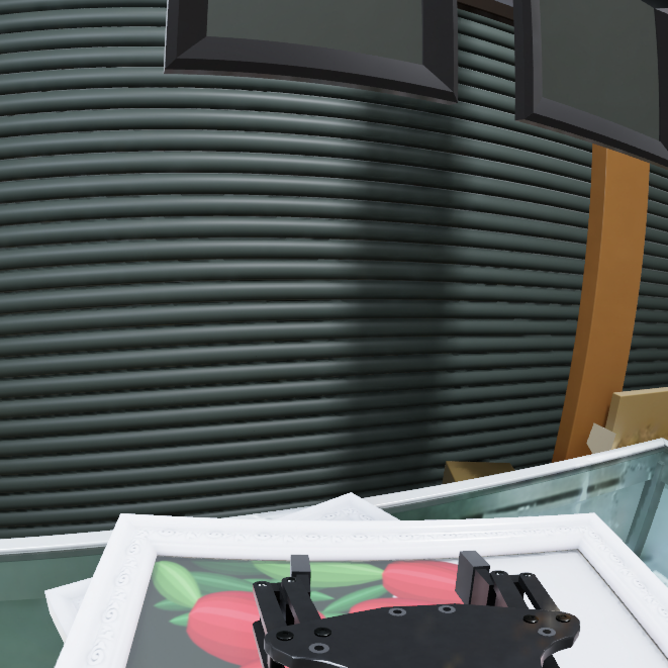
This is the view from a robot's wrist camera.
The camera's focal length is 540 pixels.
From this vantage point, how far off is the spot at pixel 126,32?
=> Somewhere near 1.56 meters.
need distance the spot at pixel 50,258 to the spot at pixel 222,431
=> Roughly 0.91 meters in a straight line.
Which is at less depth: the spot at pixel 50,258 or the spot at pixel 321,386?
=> That would be the spot at pixel 50,258.
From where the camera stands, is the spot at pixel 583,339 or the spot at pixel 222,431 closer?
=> The closer one is the spot at pixel 583,339.
